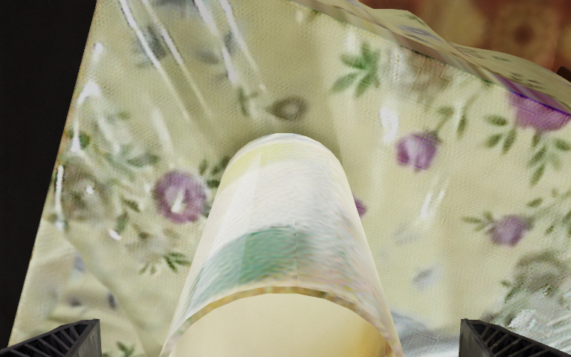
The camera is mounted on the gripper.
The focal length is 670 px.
Is the spot at pixel x=196, y=343 left or right of the gripper, and by how much? Use centimeters. Use a full sentence.
=> To line the gripper up with the spot at pixel x=196, y=343, it needs to move 2.7 cm to the left.
What's the left-right and up-down distance between where the gripper is pointing and the spot at pixel x=219, y=195? Use centimeters. Use a full sentence.
=> Getting the TCP in line with the spot at pixel x=219, y=195 takes 2.3 cm to the left and 3.2 cm up.
How much lateral travel brings the tool tip in line with the spot at pixel x=213, y=339? Use centimeters. Use a full sentence.
=> The side-to-side move that centers the gripper on the spot at pixel x=213, y=339 is 2.3 cm to the left.
